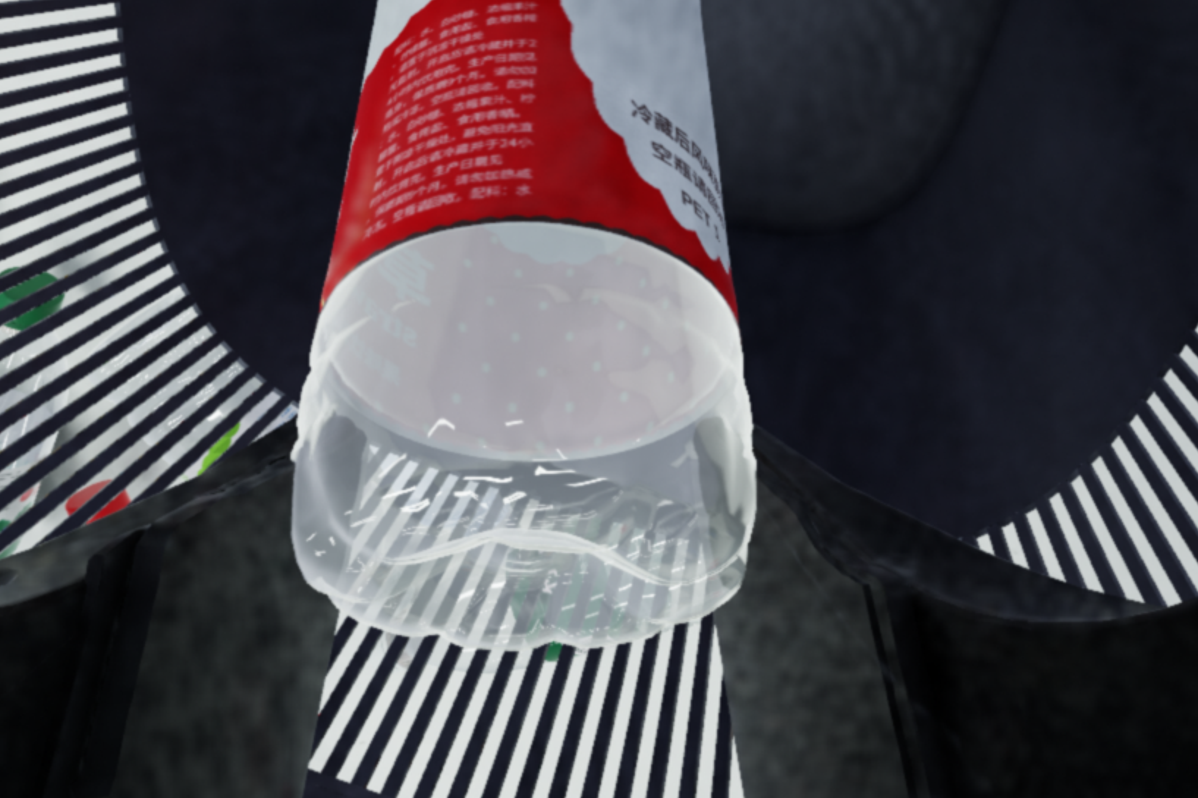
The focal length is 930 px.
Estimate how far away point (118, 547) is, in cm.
7.7
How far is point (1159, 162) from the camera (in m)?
0.201
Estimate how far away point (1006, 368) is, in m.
0.237
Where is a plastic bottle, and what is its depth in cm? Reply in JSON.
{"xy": [546, 169], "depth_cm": 11.8}
